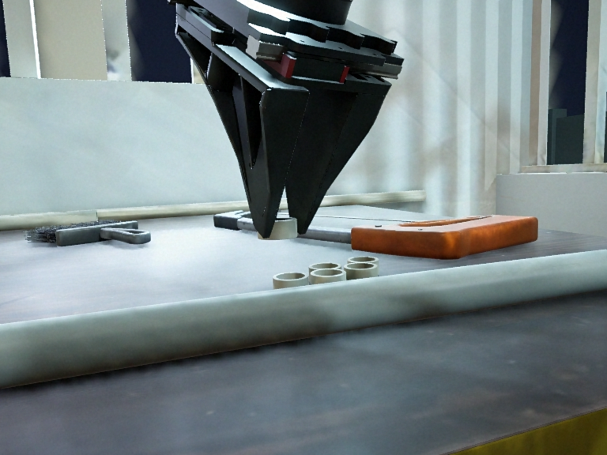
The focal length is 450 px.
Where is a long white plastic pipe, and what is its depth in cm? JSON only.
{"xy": [53, 356], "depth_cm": 15.1}
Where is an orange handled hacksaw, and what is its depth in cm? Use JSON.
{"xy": [487, 235], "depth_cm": 35.2}
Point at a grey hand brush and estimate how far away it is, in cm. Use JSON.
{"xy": [102, 230], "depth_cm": 50.4}
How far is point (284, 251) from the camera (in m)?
0.402
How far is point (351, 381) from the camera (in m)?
0.152
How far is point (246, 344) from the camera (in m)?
0.176
